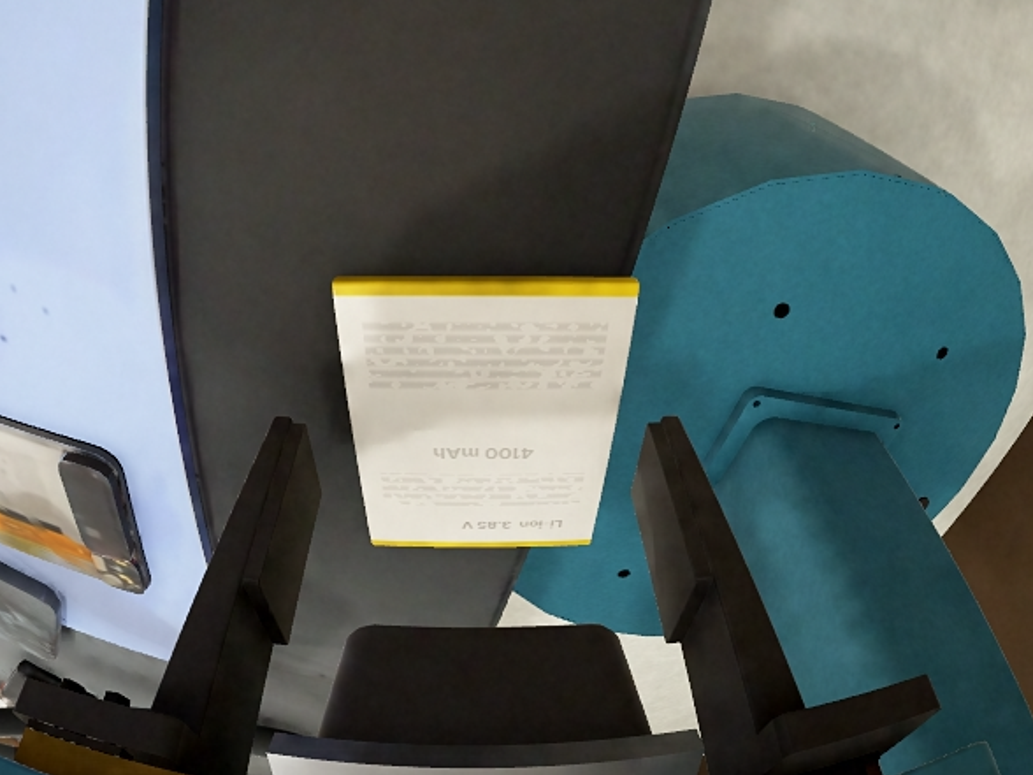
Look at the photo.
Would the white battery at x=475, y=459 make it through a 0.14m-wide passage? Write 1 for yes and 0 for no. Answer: 1
